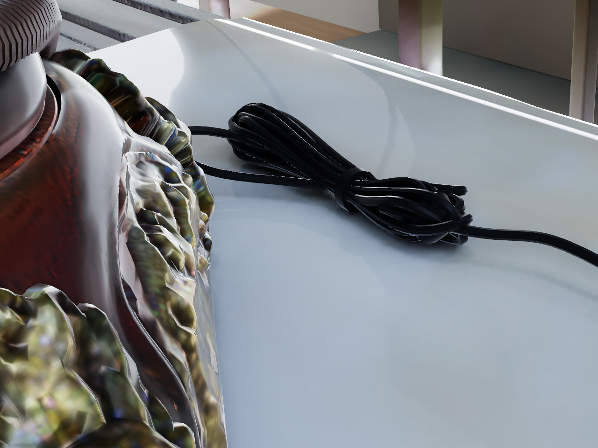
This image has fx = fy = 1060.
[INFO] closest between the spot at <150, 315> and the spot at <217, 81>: spot at <150, 315>
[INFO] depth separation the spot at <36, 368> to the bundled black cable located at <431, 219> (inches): 5
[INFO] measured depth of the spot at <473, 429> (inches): 9
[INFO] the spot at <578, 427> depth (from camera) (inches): 9
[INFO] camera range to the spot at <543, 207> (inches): 13
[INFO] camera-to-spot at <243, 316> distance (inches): 11
